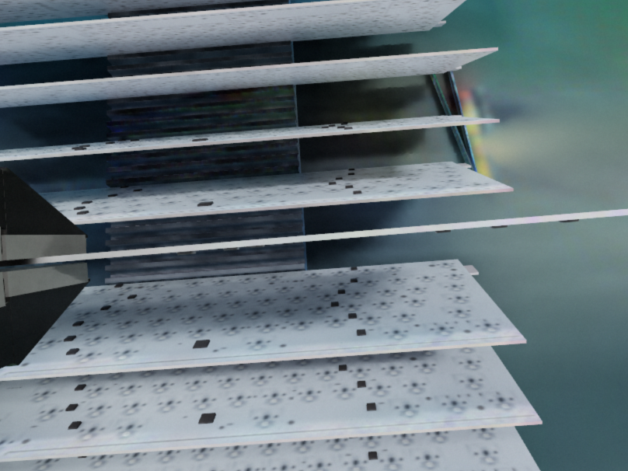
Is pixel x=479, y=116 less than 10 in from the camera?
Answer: No
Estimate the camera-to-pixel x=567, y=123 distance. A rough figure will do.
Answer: 15 in
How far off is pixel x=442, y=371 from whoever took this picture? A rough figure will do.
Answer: 11 in
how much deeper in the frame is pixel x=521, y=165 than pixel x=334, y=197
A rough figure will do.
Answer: 5 in
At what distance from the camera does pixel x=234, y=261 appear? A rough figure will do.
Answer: 14 in
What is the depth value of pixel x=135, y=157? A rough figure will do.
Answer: 15 in
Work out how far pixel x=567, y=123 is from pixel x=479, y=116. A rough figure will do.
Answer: 3 in
